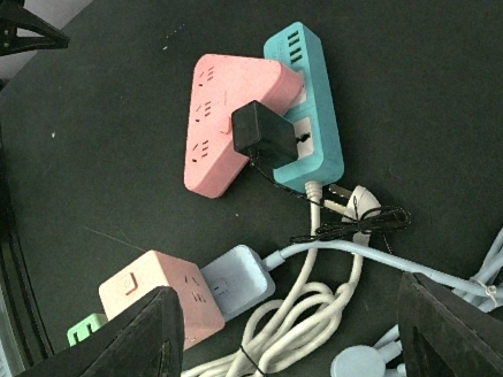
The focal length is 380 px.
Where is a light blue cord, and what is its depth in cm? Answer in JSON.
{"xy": [389, 259], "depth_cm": 24.2}
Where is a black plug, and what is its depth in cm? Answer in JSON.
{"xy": [252, 141], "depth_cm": 26.1}
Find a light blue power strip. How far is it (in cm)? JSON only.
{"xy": [250, 278], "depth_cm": 27.8}
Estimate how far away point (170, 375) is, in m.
0.081
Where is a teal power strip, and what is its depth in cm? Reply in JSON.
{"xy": [296, 56], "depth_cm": 33.2}
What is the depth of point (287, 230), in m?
0.316
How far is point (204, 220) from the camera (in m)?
0.341
